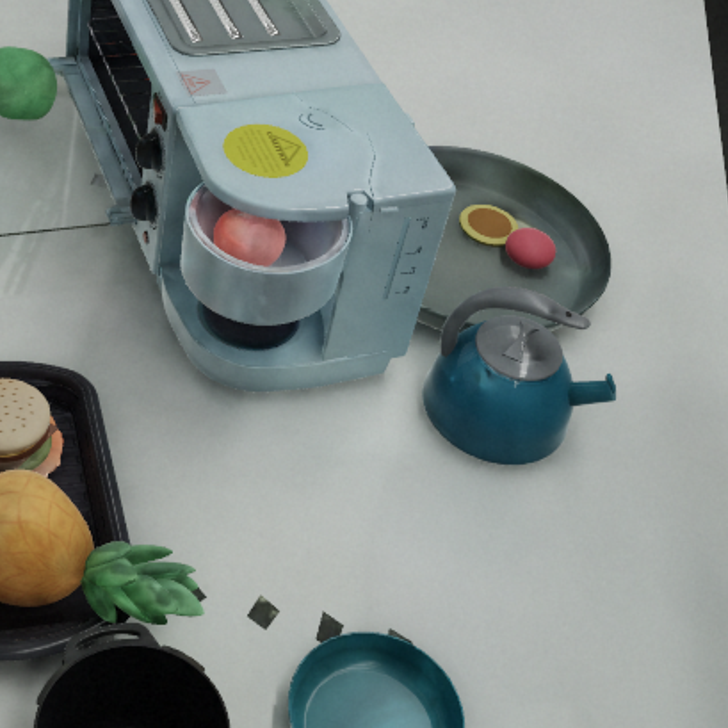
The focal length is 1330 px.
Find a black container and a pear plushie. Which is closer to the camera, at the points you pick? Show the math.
Black container: at (161, 714), depth ≈ 84.0 cm
Pear plushie: at (27, 75), depth ≈ 120.6 cm
Depths: 84.0 < 120.6
Closer to the camera: black container
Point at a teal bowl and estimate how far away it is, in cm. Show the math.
Location: (362, 711)
Opposite edges: (288, 705), (462, 705)
Apparent span = 462 - 288 = 174 px
Actual span ≈ 11.4 cm
Depth = focal length × actual span / apparent span = 1330 × 11.4 / 174 = 87.1 cm
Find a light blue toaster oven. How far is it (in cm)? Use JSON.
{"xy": [351, 157], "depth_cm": 99.2}
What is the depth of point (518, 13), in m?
1.603
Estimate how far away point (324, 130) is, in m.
1.012
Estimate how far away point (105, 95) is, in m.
1.284
